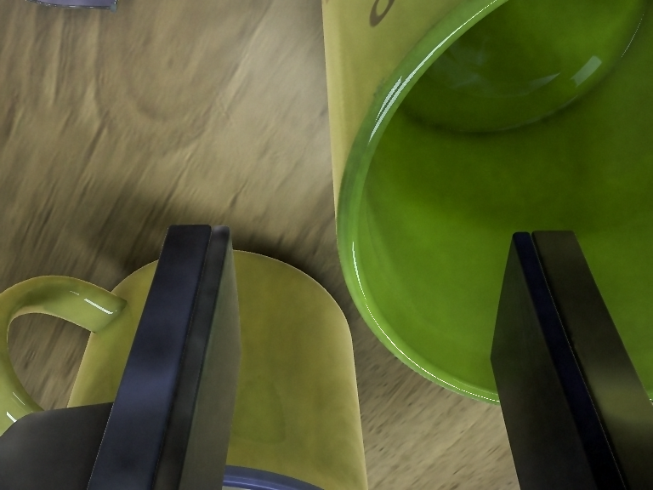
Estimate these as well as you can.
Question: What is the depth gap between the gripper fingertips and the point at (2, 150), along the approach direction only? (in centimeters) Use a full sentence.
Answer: In the gripper's forward direction, the gap from the tips to the point at (2, 150) measures 10.8 cm.

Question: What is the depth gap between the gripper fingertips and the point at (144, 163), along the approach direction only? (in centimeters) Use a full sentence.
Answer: In the gripper's forward direction, the gap from the tips to the point at (144, 163) measures 10.9 cm.

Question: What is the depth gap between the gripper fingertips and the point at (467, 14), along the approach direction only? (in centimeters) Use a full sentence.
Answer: In the gripper's forward direction, the gap from the tips to the point at (467, 14) measures 1.5 cm.

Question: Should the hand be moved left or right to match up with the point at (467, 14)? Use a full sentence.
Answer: From the hand's current position, the point at (467, 14) is to the right.

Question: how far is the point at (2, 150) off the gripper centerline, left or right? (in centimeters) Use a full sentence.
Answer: The left/right displacement of the point at (2, 150) relative to the tool tip is 9.3 cm to the left.

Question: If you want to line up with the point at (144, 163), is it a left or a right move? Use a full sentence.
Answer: To grasp the point at (144, 163), the jaws have to slide left.

